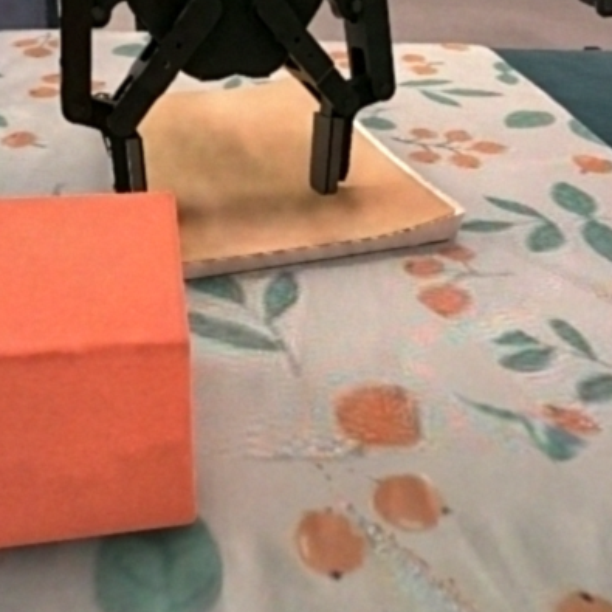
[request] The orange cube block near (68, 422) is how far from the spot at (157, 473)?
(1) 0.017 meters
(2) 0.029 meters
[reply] (2)
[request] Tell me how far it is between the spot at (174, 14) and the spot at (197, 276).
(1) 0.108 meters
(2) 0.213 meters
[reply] (1)
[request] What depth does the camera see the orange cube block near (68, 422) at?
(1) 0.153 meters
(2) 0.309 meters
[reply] (1)
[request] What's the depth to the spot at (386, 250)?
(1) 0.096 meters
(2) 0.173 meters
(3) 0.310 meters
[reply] (3)
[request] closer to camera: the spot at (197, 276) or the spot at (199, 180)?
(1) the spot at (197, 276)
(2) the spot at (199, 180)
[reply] (1)
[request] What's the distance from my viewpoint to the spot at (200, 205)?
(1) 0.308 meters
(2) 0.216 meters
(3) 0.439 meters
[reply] (1)
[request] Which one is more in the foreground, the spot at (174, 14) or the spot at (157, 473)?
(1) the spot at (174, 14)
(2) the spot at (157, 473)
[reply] (2)
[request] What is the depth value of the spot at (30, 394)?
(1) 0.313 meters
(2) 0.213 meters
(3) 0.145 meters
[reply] (3)
